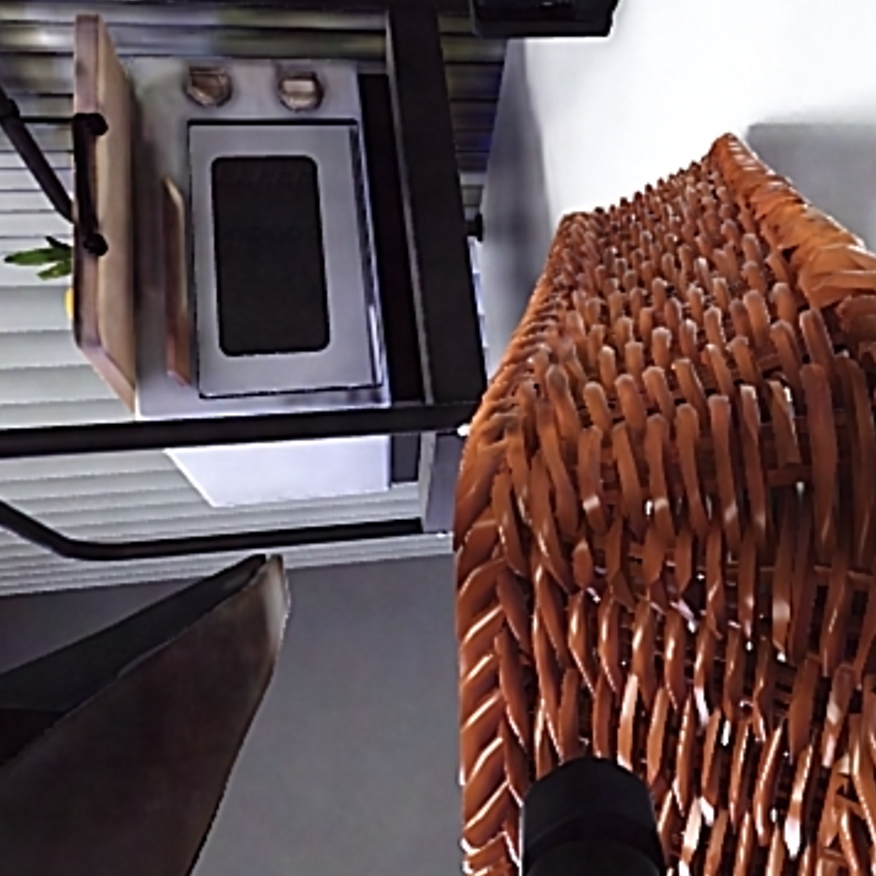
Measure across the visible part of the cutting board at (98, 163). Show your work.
Real size ~ 27.5 cm
Endpoints: (94, 12), (106, 383)
Apparent size = sqrt((106 - 94)**2 + (383 - 12)**2) = 371 px
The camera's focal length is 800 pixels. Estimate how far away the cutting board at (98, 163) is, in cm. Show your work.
Distance = focal length * real size / apparent size = 800 * 27.5 / 371 = 59.3 cm
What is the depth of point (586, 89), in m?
0.508
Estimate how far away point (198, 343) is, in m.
0.604
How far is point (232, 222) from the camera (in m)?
0.634
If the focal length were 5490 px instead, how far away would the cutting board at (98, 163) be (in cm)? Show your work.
Distance = focal length * real size / apparent size = 5490 * 27.5 / 371 = 406.9 cm
